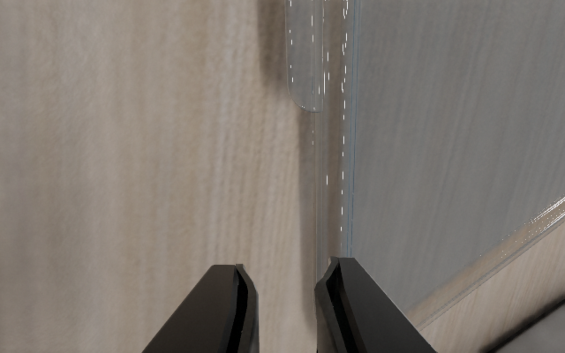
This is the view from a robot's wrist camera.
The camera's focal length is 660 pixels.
Operator: Distance of the surface at (x=324, y=308) relative to the surface at (x=196, y=63)?
1. 3.5 inches
2. 1.2 inches
3. 2.5 inches
4. 1.8 inches
Robot: 3. 2.5 inches
Operator: need distance the surface at (x=224, y=101) to the surface at (x=201, y=333)
1. 9.2 inches
2. 4.0 inches
3. 6.1 inches
4. 2.7 inches
Robot: 4. 2.7 inches
Operator: What's the distance between the surface at (x=132, y=337) and the surface at (x=167, y=62)?
1. 1.2 inches
2. 2.3 inches
Robot: 2. 2.3 inches
Operator: Where along the depth axis is the surface at (x=201, y=333), counting from the camera?
1. 3.8 inches
2. 5.7 inches
3. 2.6 inches
4. 8.4 inches
Robot: 3. 2.6 inches
Operator: Depth to the surface at (x=224, y=101), please.
1. 36.1 inches
2. 5.0 inches
3. 9.6 inches
4. 18.6 inches
Robot: 2. 5.0 inches
Operator: Guess how far the surface at (x=196, y=63) is from the lens.
1. 2.8 inches
2. 7.7 inches
3. 4.6 inches
4. 12.7 inches
Robot: 3. 4.6 inches
Operator: Tell me how far into the scene the surface at (x=132, y=337) sits, measured from the camera.
1. 2.8 inches
2. 5.4 inches
3. 0.7 inches
4. 1.4 inches
Robot: 2. 5.4 inches
